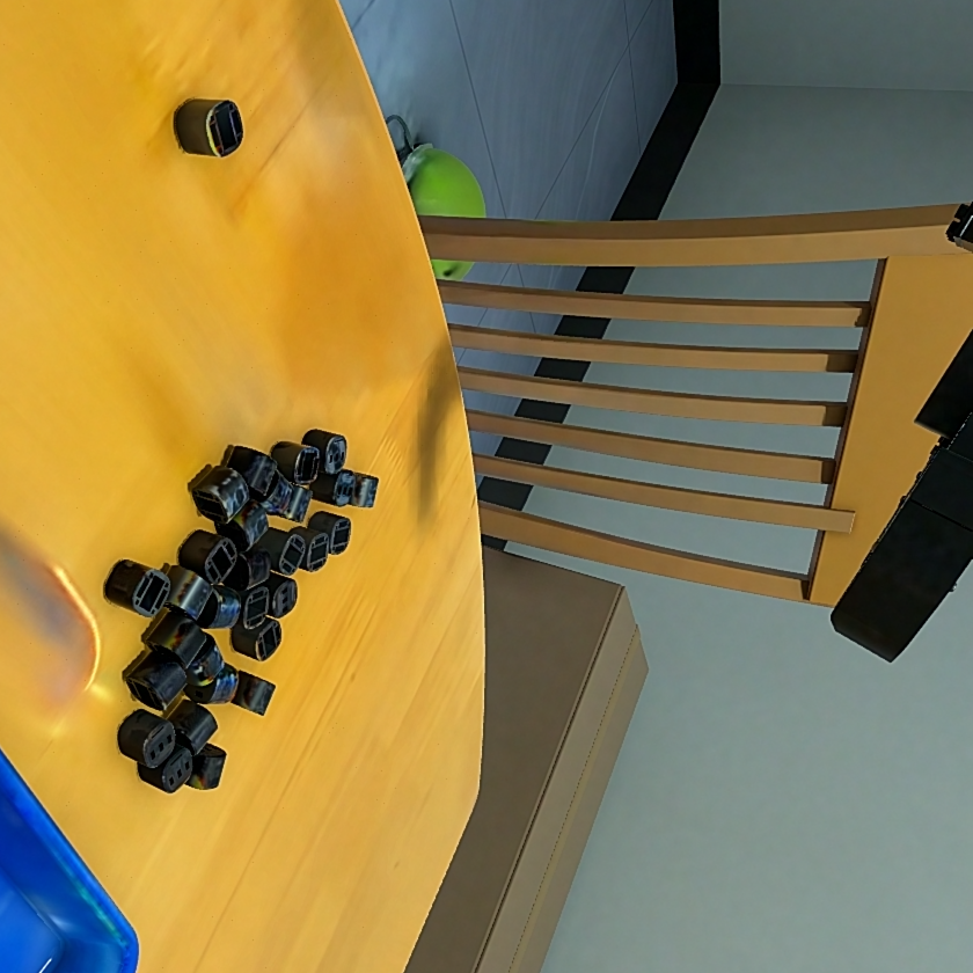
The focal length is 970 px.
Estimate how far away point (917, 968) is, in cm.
164.8
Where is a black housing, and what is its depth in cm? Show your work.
Pixel: (167, 639)
Edge pixels: (156, 625), (197, 653)
Apparent span = √((197 - 156)² + (653 - 625)²) = 50 px
Real span ≈ 1.7 cm
Distance = focal length × real span / apparent span = 970 × 1.7 / 50 = 33.0 cm
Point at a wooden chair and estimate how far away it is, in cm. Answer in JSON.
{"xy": [927, 264], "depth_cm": 84.2}
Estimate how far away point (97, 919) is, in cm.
30.2
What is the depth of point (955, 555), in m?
0.332
